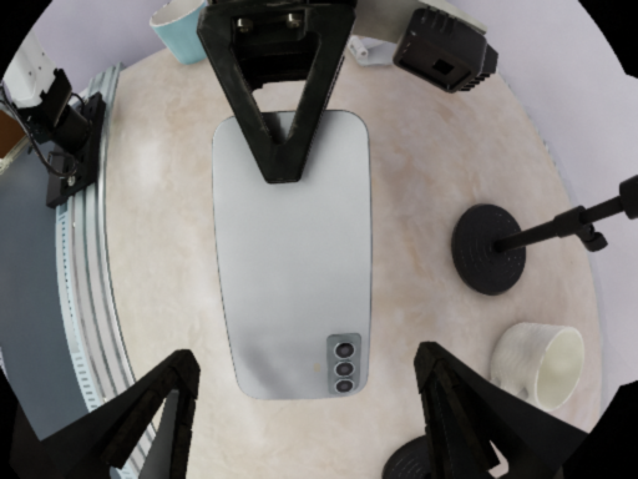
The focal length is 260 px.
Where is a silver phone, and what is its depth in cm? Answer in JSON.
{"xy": [279, 281], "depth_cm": 11.7}
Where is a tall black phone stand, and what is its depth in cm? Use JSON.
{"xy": [475, 240], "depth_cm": 26.4}
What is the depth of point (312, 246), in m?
0.115
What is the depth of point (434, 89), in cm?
33.0
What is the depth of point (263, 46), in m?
0.089
